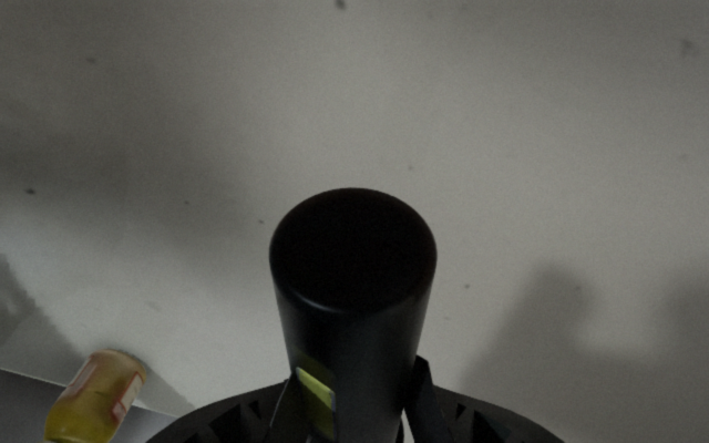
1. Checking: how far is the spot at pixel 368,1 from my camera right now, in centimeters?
16.0 centimeters from the camera.
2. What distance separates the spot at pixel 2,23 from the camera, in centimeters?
18.8 centimeters from the camera.
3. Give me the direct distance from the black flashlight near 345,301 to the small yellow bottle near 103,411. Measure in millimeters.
About 295 millimeters apart.
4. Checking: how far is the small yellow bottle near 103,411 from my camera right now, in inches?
It's about 11.6 inches away.
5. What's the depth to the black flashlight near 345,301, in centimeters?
It's 6.5 centimeters away.
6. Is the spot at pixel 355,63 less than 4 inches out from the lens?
nope
